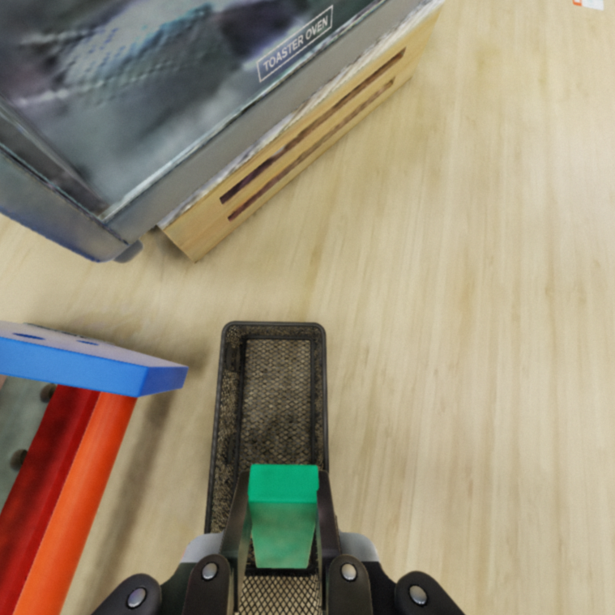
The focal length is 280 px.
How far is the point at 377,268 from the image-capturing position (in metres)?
0.237

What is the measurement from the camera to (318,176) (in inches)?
9.85

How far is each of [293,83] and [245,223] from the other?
0.111 metres

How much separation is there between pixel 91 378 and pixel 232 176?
0.139m

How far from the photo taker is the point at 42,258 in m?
0.219

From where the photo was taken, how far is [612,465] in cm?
22.1

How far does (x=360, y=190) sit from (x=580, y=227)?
19.9 centimetres

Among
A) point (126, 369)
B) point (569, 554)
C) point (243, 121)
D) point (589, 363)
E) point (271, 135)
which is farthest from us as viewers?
point (589, 363)

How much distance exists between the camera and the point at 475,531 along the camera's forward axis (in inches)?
8.18

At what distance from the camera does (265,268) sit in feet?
0.757

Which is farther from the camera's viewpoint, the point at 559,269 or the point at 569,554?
the point at 559,269

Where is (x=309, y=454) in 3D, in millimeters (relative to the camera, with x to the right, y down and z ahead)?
(0, 99, 208)

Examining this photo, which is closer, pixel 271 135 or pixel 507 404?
pixel 271 135

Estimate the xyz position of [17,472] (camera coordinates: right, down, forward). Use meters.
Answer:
(-0.190, 0.104, 0.186)

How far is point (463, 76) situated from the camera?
0.932 ft

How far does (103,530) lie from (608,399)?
0.366m

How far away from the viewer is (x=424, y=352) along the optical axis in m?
0.227
